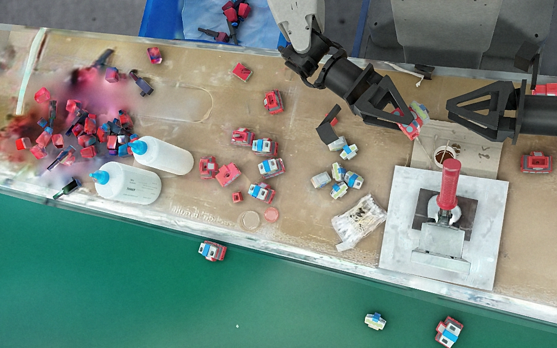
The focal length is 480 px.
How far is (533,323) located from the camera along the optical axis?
0.83m

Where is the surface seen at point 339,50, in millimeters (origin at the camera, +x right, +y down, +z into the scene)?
(100, -201, 779)

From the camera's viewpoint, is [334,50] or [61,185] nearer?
[61,185]

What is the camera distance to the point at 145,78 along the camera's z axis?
115.1 centimetres

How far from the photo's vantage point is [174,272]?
1.06 m

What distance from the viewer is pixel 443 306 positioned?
881 mm

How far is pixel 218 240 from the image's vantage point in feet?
3.38

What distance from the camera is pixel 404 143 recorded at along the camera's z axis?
0.94m

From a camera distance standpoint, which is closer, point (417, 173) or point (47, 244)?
point (417, 173)

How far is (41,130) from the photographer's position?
122.5 centimetres

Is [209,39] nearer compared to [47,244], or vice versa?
[47,244]

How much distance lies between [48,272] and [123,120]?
16.37 inches

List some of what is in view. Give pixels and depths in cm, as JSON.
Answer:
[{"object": "white bottle", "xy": [123, 177], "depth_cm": 95.7}, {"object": "press", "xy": [471, 258], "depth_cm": 85.7}, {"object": "block", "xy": [420, 117], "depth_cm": 72.5}]

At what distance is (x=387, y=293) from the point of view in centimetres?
91.4

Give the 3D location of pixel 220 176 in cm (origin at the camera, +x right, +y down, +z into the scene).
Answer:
(-12.5, 0.6, 101.8)

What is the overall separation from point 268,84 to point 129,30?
1314 millimetres

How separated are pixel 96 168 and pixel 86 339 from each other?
399 millimetres

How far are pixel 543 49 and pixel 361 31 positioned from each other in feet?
1.84
